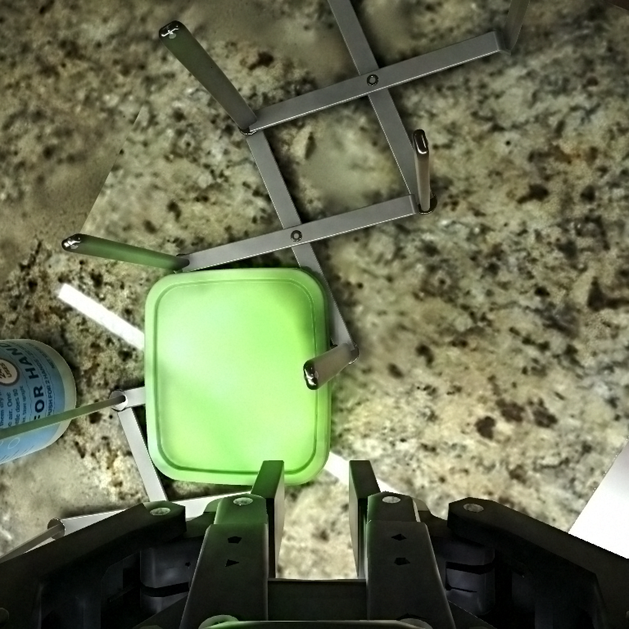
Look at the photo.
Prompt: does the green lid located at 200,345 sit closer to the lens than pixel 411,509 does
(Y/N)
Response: N

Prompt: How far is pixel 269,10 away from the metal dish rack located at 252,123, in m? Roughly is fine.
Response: 0.07 m

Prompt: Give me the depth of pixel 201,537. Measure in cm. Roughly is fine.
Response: 11 cm

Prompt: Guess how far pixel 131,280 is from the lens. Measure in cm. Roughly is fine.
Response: 29 cm

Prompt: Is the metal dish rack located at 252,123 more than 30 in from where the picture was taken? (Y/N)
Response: N

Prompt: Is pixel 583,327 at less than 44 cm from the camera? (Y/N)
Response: Y

